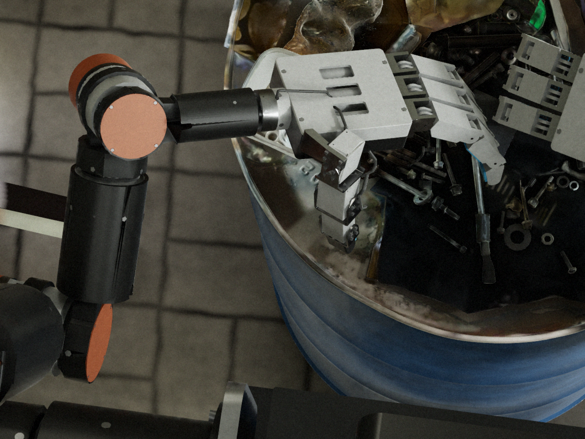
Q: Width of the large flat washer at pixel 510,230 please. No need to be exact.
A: Close to 3 cm.
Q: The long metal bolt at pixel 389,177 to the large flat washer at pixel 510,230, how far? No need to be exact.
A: That's roughly 14 cm.
